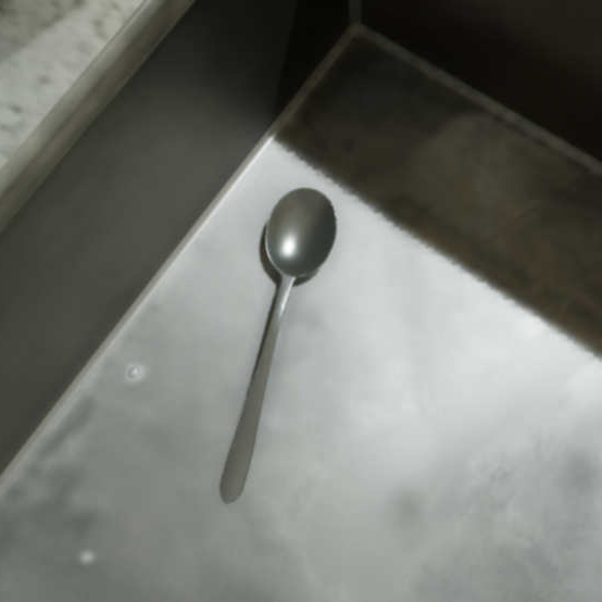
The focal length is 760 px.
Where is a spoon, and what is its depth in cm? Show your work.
Position in the image: (311, 241)
Endpoints: (233, 500), (311, 189)
Size in pixels = sqrt((311 - 233)**2 + (500 - 189)**2) = 321 px
Real size ~ 16.3 cm
Depth = focal length * real size / size in pixels = 760 * 16.3 / 321 = 38.6 cm
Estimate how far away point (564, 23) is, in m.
0.328
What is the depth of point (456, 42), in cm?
38.7
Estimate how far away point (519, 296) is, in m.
0.389
